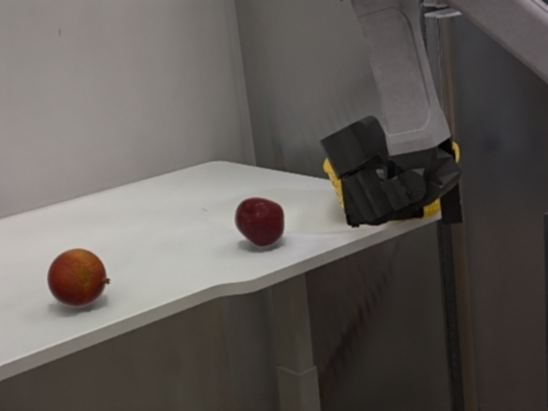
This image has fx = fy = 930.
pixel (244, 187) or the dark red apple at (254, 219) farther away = pixel (244, 187)
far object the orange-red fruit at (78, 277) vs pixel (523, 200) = pixel (523, 200)
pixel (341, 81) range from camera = 166 cm
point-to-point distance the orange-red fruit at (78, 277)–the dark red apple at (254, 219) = 27 cm
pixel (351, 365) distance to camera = 187 cm
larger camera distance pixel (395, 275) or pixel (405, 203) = pixel (395, 275)
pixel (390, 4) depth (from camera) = 100 cm
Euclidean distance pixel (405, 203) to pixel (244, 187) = 64 cm
